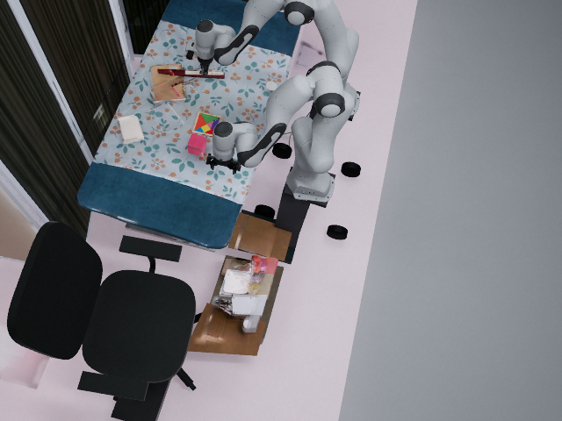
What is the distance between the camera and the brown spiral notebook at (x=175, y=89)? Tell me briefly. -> Its depth is about 2.62 m.
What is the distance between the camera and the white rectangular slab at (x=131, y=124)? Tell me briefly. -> Its depth is about 2.51 m.
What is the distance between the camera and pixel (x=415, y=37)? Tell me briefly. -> Its depth is about 3.86 m.
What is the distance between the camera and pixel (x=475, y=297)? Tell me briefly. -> Its depth is about 3.12 m.
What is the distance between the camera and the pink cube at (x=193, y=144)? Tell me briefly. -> Its depth is about 2.44 m.
